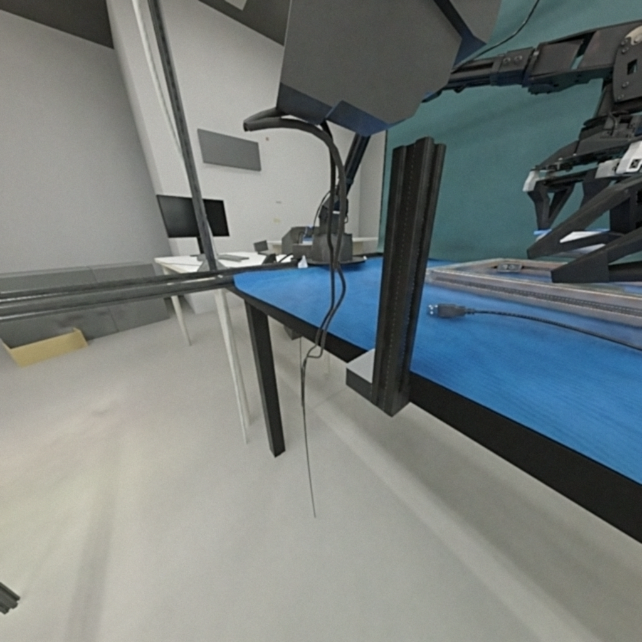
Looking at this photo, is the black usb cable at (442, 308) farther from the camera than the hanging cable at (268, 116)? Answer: Yes
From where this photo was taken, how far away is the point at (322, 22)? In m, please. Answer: The depth is 0.064 metres.
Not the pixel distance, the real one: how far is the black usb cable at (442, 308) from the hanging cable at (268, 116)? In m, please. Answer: I'd say 0.251 metres.
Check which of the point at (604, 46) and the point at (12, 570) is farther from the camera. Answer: The point at (12, 570), I'd say.
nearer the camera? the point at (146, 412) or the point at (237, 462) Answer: I'd say the point at (237, 462).
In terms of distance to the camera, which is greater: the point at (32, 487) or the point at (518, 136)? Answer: The more distant is the point at (32, 487).
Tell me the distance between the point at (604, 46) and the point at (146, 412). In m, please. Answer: Estimated: 1.748 metres.
